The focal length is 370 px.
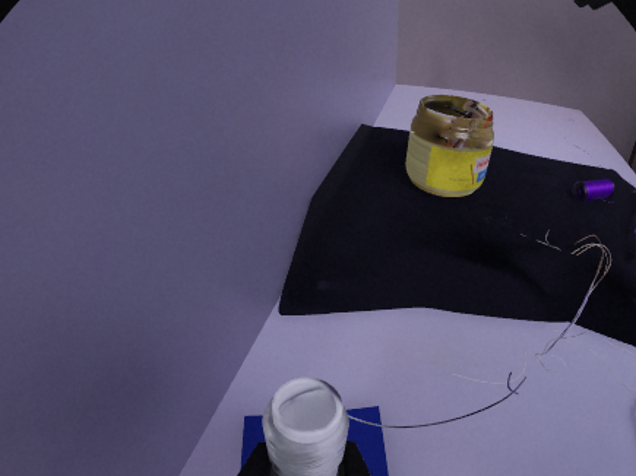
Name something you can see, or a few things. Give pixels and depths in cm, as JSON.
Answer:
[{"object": "purple thread spool", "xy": [592, 186], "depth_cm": 28.7}, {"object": "honey jar", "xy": [440, 161], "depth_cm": 27.8}, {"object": "white thread spool", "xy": [313, 419], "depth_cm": 8.2}]

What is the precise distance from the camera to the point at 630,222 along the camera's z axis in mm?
270

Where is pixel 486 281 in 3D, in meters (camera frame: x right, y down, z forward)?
(0.112, 0.030, 0.228)

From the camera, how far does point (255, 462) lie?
0.076 metres

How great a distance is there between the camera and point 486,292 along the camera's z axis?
0.720 ft

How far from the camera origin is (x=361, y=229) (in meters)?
0.275

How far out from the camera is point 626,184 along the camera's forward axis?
326 millimetres

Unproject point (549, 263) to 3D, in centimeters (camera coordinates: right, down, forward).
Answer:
(17.2, 2.1, 23.6)

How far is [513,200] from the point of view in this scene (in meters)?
0.302

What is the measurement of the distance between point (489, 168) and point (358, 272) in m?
0.210

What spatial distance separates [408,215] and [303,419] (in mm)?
228

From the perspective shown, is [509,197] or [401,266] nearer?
[401,266]

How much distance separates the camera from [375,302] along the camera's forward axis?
0.218 metres

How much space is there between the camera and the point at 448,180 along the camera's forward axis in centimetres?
28.6

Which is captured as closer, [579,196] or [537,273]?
[537,273]

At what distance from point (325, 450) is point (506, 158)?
39.3 cm

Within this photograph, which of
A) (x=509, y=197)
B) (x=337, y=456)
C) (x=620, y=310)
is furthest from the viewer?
(x=509, y=197)

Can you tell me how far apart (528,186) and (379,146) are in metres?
0.166
